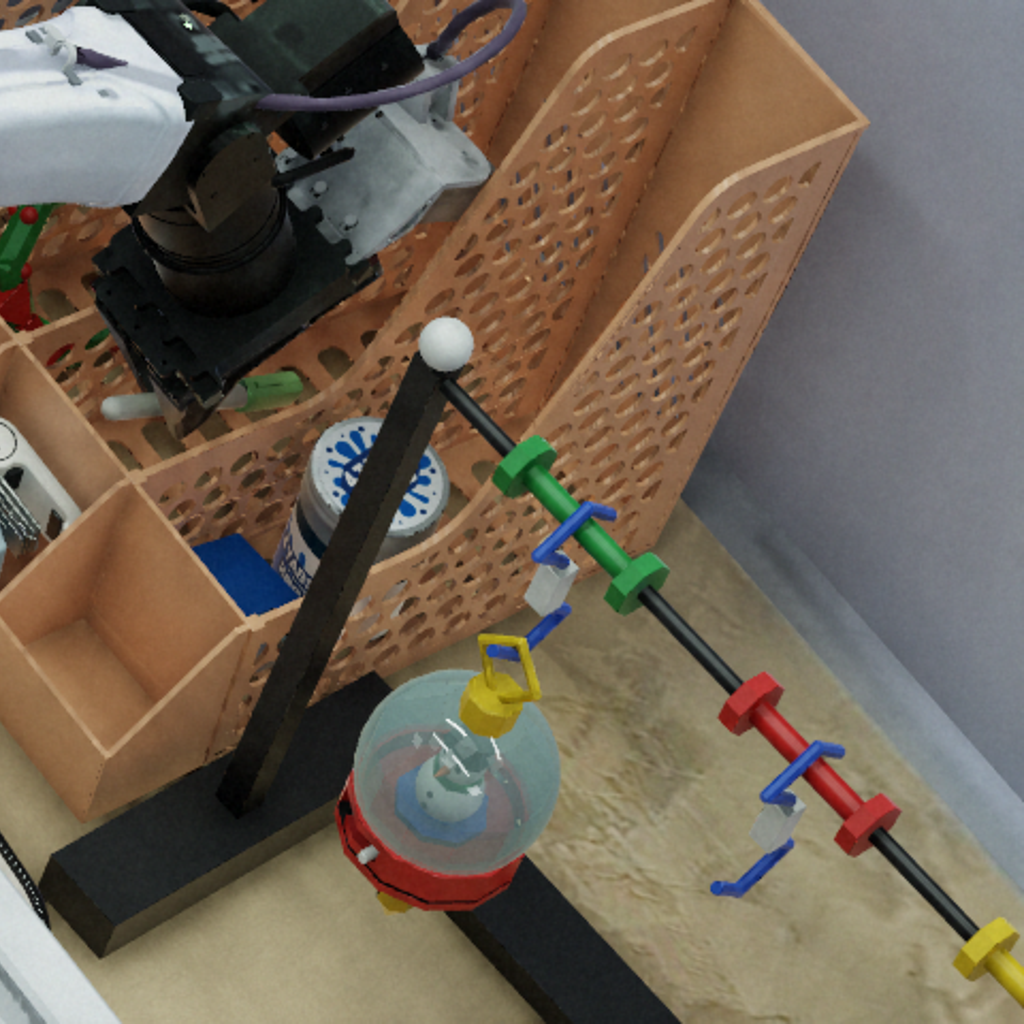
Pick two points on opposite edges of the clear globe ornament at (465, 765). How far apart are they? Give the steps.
Actual size ≈ 7.9 cm
Edge pixels: (361, 732), (558, 796)
Apparent size = sqrt((558 - 361)^2 + (796 - 732)^2) = 207 px
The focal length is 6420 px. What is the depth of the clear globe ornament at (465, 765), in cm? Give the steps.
Depth = focal length * actual size / apparent size = 6420 * 7.9 / 207 = 245.0 cm
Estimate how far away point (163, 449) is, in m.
2.713
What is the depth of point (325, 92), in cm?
247.0
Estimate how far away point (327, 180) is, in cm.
257.0
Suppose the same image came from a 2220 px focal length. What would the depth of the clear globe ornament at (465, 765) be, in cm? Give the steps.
Depth = focal length * actual size / apparent size = 2220 * 7.9 / 207 = 84.7 cm
